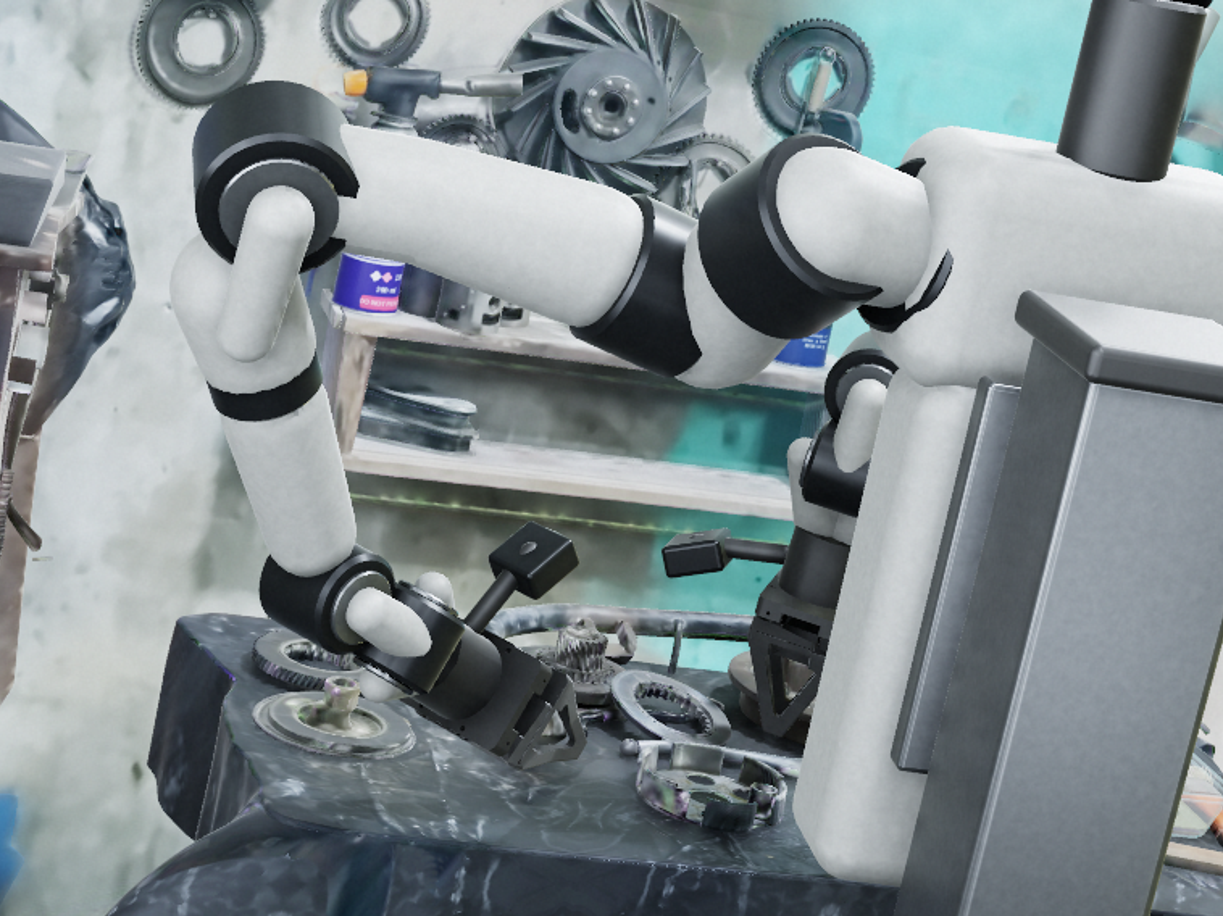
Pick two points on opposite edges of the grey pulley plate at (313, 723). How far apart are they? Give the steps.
Physical size ≈ 11.1 cm
Edges: (256, 704), (411, 726)
Apparent size = √((411 - 256)² + (726 - 704)²) = 157 px
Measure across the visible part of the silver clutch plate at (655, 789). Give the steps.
Physical size ≈ 10.7 cm
Edges: (637, 773), (783, 802)
Apparent size = √((783 - 637)² + (802 - 773)²) = 149 px
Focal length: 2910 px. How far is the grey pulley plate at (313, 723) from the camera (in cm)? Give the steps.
Depth = focal length × physical size / apparent size = 2910 × 11.1 / 157 = 205.7 cm
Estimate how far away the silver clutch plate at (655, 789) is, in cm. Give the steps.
Depth = focal length × physical size / apparent size = 2910 × 10.7 / 149 = 209.0 cm
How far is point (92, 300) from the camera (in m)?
2.58
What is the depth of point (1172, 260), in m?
1.53
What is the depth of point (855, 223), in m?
1.50
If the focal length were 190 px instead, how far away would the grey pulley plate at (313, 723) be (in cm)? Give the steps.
Depth = focal length × physical size / apparent size = 190 × 11.1 / 157 = 13.4 cm
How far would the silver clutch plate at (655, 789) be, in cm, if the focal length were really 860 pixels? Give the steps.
Depth = focal length × physical size / apparent size = 860 × 10.7 / 149 = 61.8 cm
